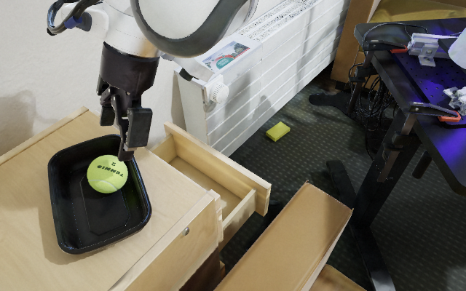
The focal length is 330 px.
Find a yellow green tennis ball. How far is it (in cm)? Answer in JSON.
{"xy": [103, 174], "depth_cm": 54.2}
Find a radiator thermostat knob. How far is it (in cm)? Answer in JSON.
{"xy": [221, 95], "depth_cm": 102.1}
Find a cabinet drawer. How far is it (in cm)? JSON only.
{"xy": [219, 214], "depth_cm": 65.0}
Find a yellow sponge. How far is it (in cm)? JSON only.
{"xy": [279, 128], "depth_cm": 168.9}
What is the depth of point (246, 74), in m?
1.165
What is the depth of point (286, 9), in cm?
130.7
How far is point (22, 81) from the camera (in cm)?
69.8
